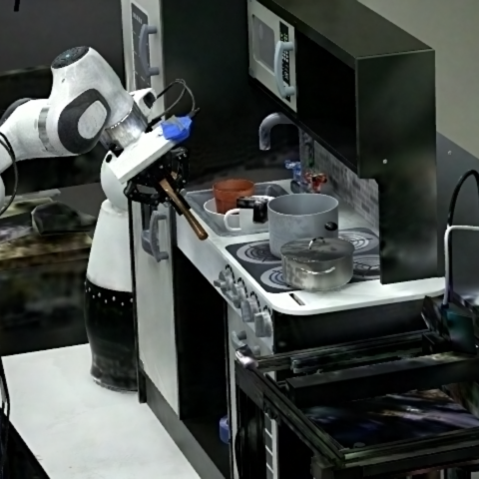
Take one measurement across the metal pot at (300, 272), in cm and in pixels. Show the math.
Real size: about 11.3 cm
Edge pixels: (282, 269), (353, 270)
Size in the image = sqrt((353 - 282)^2 + (270 - 269)^2) = 71 px
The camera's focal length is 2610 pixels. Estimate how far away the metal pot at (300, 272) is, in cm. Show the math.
Distance = focal length * real size / size in the image = 2610 * 11.3 / 71 = 415.4 cm
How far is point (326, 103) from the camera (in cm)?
440.4
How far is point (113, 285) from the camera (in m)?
5.105
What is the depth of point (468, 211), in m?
4.691
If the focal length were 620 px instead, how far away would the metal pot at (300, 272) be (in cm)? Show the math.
Distance = focal length * real size / size in the image = 620 * 11.3 / 71 = 98.7 cm
